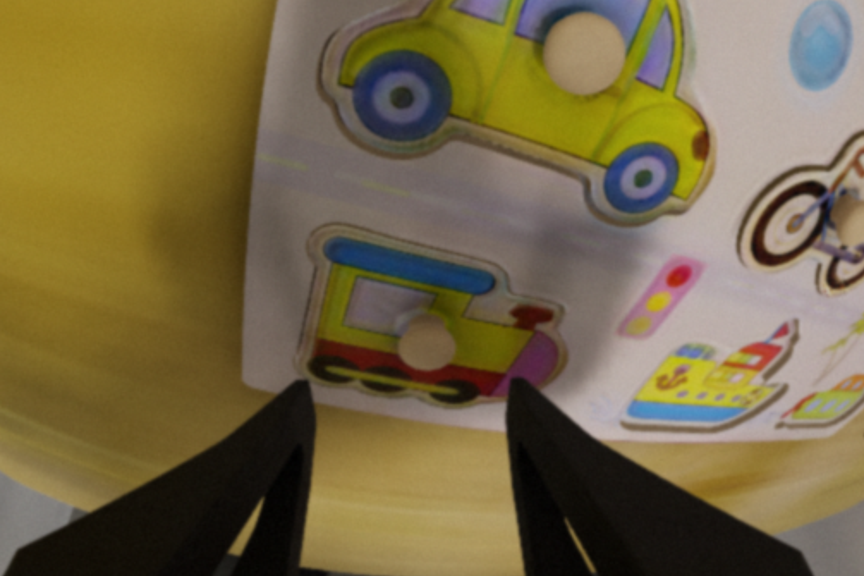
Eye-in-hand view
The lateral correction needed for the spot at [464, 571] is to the right.
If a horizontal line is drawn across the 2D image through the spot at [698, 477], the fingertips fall above it.
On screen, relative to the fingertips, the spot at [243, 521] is lower.
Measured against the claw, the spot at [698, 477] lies right.
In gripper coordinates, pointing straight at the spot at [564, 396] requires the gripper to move down.
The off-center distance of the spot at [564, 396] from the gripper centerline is 4.3 cm to the right.
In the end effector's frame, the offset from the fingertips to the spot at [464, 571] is 3.8 cm to the right, 26.0 cm down and 8.1 cm forward.
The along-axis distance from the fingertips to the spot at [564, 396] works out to 1.4 cm.
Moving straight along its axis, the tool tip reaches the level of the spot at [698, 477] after 4.4 cm.
